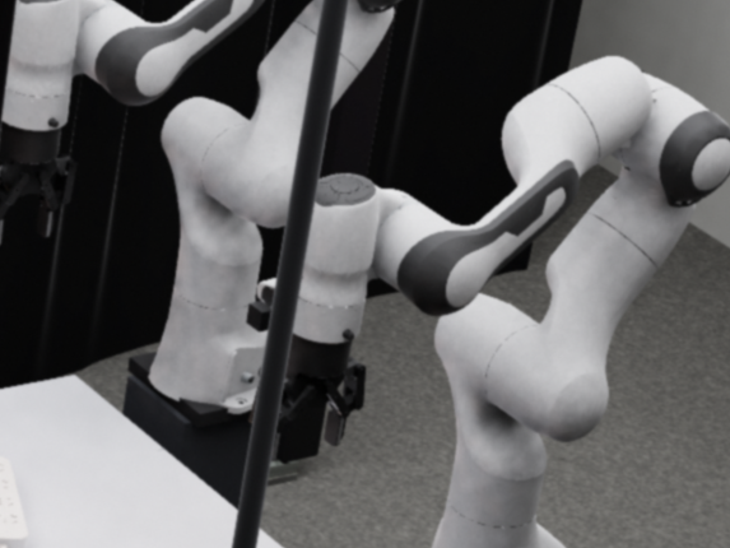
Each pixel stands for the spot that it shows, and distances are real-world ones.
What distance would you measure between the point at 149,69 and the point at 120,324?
2055 millimetres

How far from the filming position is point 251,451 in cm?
241.5

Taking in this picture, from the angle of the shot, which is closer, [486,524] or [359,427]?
[486,524]

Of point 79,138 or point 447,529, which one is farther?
point 79,138

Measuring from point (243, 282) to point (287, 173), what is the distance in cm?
20.0

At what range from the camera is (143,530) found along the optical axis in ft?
14.169

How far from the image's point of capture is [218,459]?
466.2 cm

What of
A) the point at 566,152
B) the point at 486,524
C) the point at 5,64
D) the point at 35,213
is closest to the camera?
the point at 5,64

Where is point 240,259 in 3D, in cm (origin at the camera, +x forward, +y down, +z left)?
(454.2, -1.9, 16.6)

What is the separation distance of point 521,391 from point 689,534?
6.566ft

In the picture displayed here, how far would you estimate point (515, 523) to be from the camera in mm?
4166

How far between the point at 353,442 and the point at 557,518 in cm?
39.6

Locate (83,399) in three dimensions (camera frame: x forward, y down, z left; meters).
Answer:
(4.603, 0.169, 0.379)

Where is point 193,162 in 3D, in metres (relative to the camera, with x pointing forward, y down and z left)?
(4.511, -0.147, 0.227)

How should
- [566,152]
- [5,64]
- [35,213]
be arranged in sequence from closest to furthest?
[5,64] < [566,152] < [35,213]

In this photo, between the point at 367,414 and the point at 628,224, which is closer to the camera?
the point at 628,224

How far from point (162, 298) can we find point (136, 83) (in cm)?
209.4

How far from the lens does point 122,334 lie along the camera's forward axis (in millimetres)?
6227

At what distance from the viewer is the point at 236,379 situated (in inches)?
181.77

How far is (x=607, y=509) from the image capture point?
602.1 cm

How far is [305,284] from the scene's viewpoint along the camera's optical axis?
382.0cm

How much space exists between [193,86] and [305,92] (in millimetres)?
1627

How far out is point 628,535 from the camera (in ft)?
19.515
